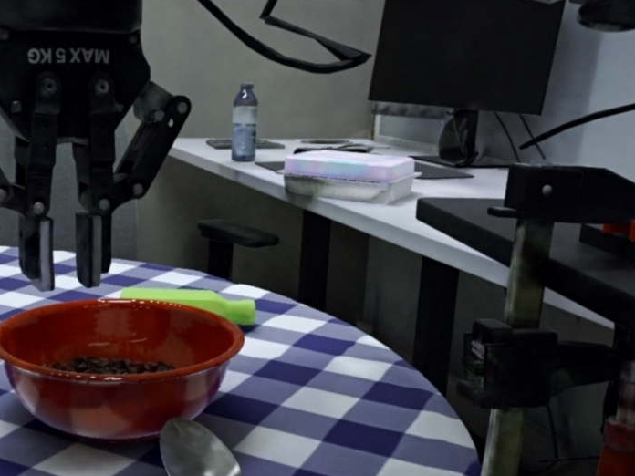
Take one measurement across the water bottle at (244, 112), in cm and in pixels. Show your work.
True size ≈ 18.2 cm
Edge pixels: (243, 162), (246, 83)
Size in pixels = √((246 - 243)² + (162 - 83)²) = 79 px
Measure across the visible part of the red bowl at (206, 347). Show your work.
True size ≈ 13.4 cm
Edge pixels: (4, 370), (227, 370)
Size in pixels = 227 - 4 = 223 px
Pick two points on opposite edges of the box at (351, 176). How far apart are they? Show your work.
True size ≈ 24.8 cm
Edge pixels: (277, 170), (413, 182)
Size in pixels = √((413 - 277)² + (182 - 170)²) = 137 px
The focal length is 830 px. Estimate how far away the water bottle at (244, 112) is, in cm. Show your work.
Distance from the camera = focal length · true size / size in pixels = 830 · 18.2 / 79 = 191.2 cm
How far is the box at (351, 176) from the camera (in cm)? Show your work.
Distance from the camera = focal length · true size / size in pixels = 830 · 24.8 / 137 = 150.2 cm
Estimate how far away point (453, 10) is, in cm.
201.2
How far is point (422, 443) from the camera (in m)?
0.52
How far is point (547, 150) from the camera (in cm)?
191.9
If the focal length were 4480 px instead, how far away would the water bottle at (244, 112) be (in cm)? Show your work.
Distance from the camera = focal length · true size / size in pixels = 4480 · 18.2 / 79 = 1032.1 cm
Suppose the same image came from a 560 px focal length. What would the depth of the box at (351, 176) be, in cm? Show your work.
Distance from the camera = focal length · true size / size in pixels = 560 · 24.8 / 137 = 101.4 cm
